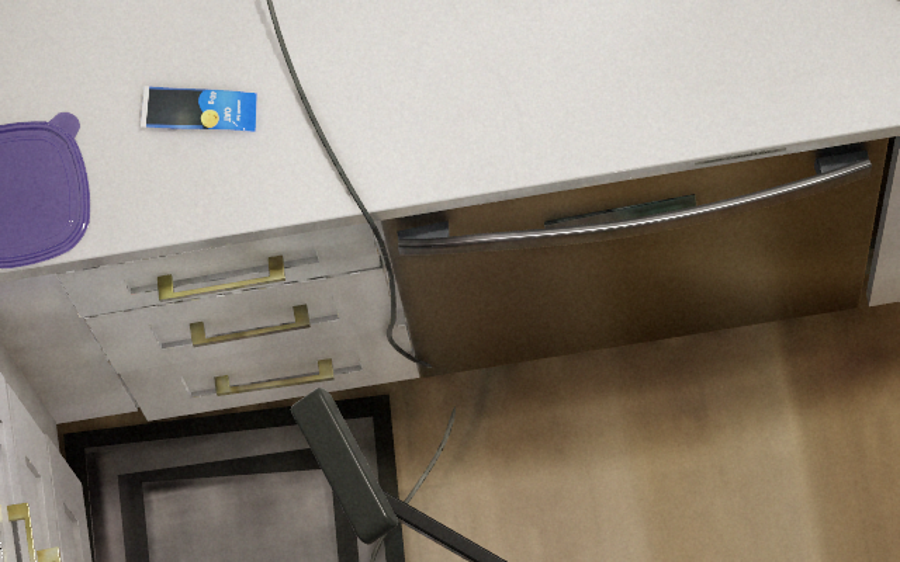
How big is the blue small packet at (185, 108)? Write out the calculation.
True size ≈ 13.2 cm
Edges: (142, 106), (255, 112)
Size in pixels = √((255 − 142)² + (112 − 106)²) = 113 px
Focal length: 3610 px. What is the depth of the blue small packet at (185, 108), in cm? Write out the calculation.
Distance = focal length × true size / size in pixels = 3610 × 13.2 / 113 = 421.7 cm
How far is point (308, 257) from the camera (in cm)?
431.1
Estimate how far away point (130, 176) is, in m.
4.163
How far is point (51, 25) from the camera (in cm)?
422.1
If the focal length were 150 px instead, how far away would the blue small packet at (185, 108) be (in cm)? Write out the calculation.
Distance = focal length × true size / size in pixels = 150 × 13.2 / 113 = 17.5 cm
